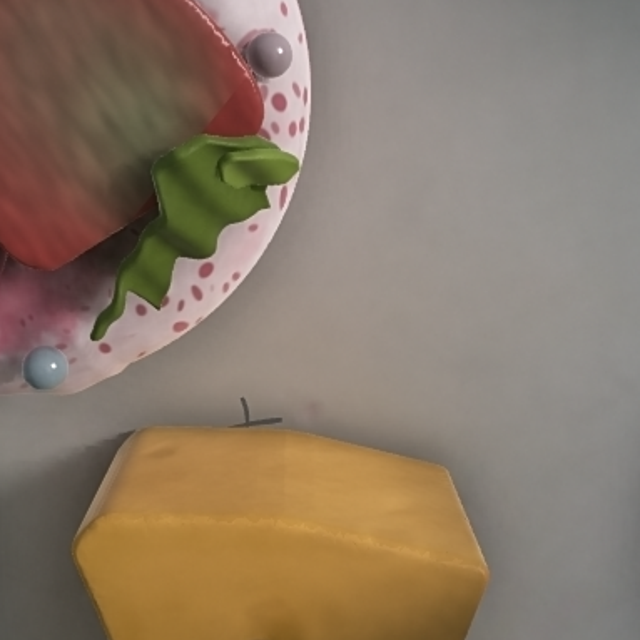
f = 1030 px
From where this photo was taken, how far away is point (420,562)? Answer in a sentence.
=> I'd estimate 115 millimetres.
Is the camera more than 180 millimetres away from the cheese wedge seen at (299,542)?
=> no
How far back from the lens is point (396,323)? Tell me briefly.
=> 143 millimetres from the camera.
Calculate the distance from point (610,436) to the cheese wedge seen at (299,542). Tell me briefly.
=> About 55 millimetres, straight-line.
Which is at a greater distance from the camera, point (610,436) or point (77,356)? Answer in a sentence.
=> The more distant is point (610,436).
